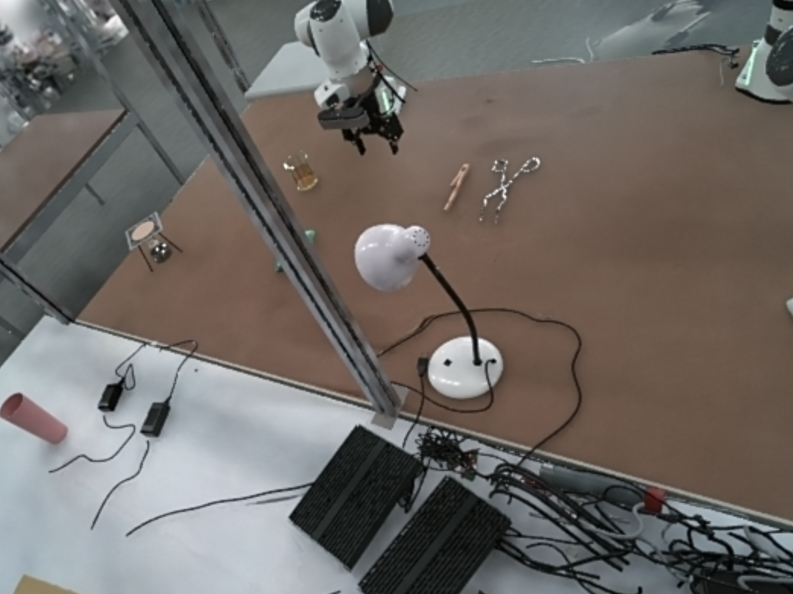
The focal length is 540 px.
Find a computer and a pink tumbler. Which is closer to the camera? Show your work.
Computer: pixel (369, 465), depth ≈ 99.8 cm
Pink tumbler: pixel (47, 423), depth ≈ 141.4 cm
Compare the depths: 99.8 < 141.4
Closer to the camera: computer
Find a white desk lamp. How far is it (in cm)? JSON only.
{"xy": [403, 251], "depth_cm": 87.8}
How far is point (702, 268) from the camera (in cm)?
101.8
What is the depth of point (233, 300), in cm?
152.6
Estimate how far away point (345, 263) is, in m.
1.427
